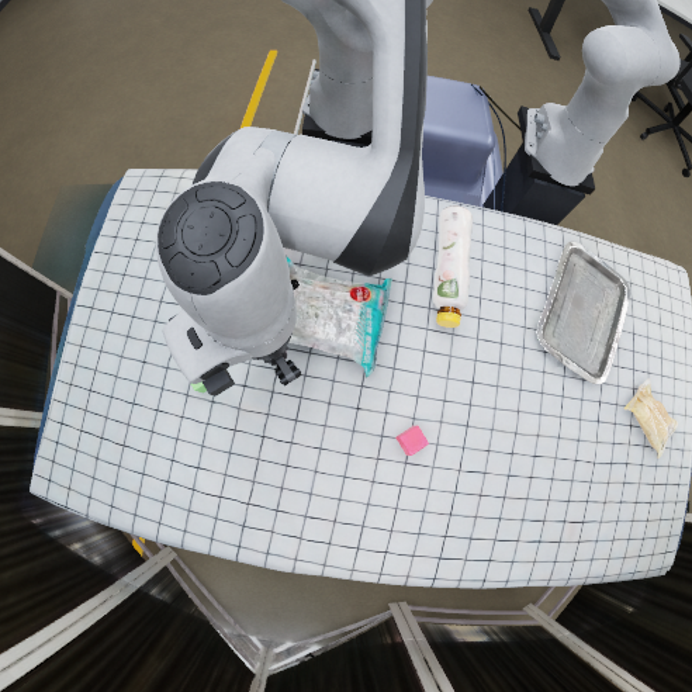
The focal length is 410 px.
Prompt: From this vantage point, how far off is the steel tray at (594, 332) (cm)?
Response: Measured from the camera, the steel tray at (594, 332) is 71.8 centimeters away.

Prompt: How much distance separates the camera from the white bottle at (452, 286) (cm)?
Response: The white bottle at (452, 286) sits 65.3 centimeters from the camera.

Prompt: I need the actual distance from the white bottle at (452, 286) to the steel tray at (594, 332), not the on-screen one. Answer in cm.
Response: The straight-line distance between the white bottle at (452, 286) and the steel tray at (594, 332) is 33.8 centimeters.

